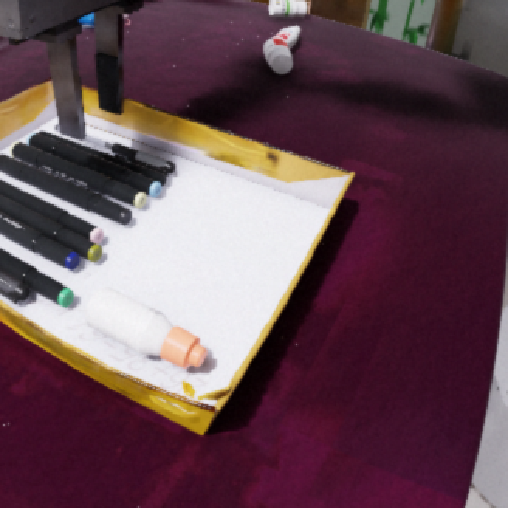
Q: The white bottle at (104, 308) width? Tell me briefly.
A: Close to 1.1 inches.
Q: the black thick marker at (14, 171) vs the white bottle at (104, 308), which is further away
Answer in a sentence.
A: The black thick marker is the farther one.
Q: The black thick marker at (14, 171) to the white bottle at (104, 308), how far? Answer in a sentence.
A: The distance is about 7.5 inches.
